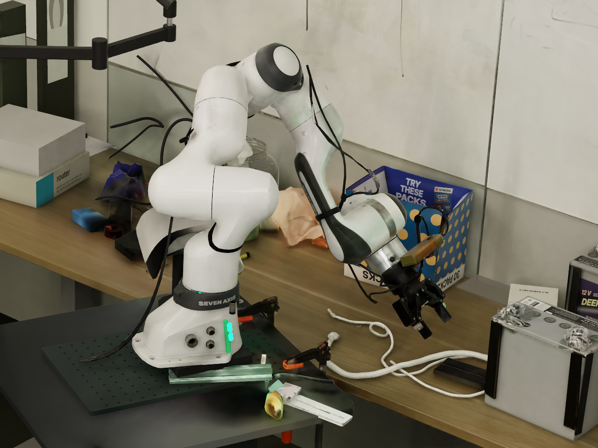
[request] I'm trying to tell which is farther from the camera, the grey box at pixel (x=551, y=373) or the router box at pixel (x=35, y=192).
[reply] the router box
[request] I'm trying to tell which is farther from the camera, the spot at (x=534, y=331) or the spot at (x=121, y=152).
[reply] the spot at (x=121, y=152)
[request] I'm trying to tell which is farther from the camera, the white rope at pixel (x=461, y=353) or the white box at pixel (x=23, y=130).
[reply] the white box
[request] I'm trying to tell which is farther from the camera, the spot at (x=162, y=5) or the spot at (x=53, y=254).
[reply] the spot at (x=53, y=254)
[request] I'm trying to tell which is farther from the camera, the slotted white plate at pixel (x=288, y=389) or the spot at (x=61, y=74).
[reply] the spot at (x=61, y=74)
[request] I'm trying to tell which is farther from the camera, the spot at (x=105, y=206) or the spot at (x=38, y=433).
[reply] the spot at (x=105, y=206)
